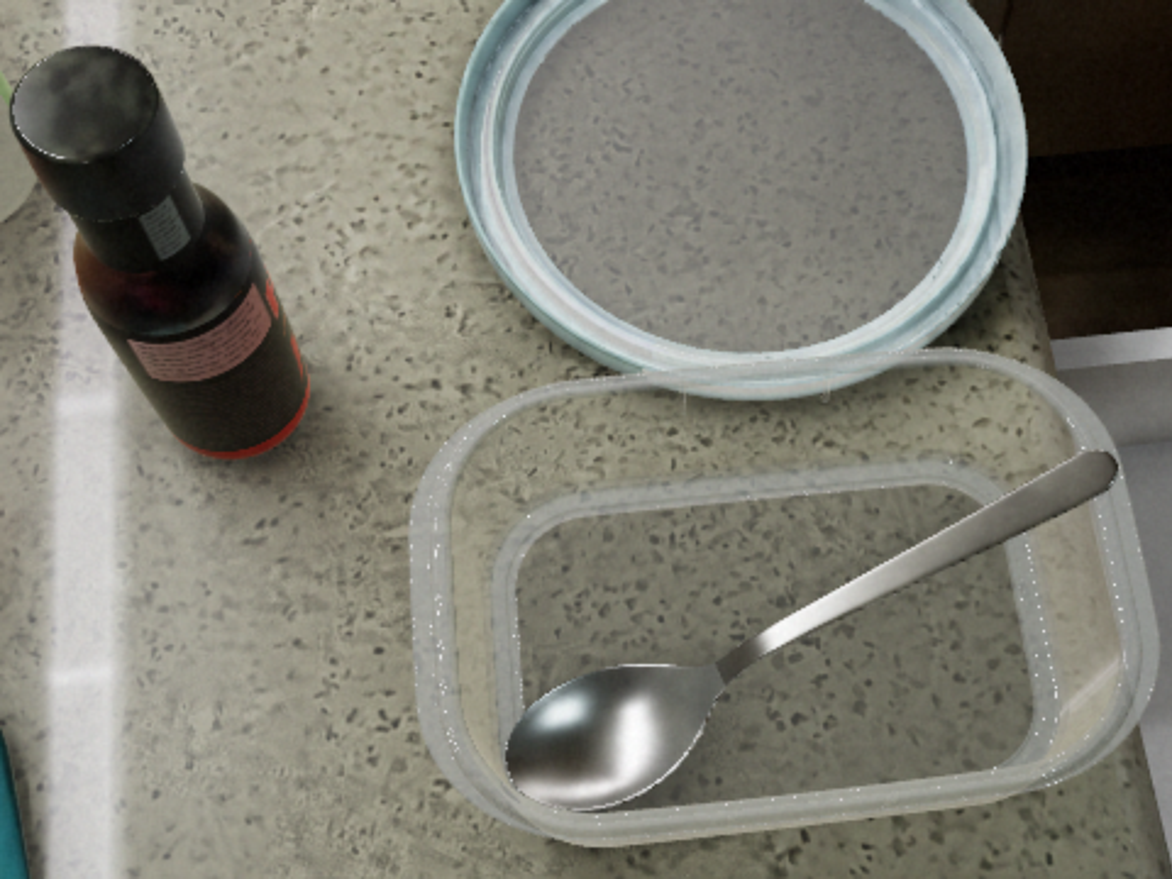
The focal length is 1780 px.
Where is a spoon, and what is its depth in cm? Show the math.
Pixel: (645, 738)
Endpoints: (513, 783), (1113, 483)
Size in the image = √((1113 − 513)² + (783 − 483)²) = 671 px
True size ≈ 18.7 cm
Depth = focal length × true size / size in the image = 1780 × 18.7 / 671 = 49.6 cm
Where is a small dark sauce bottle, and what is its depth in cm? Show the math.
Pixel: (228, 391)
Endpoints: (117, 354), (273, 287)
Size in the image = √((273 − 117)² + (354 − 287)²) = 170 px
True size ≈ 4.5 cm
Depth = focal length × true size / size in the image = 1780 × 4.5 / 170 = 47.1 cm
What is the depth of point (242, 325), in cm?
47.8
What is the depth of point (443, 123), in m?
0.598
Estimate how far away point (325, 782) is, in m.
0.503
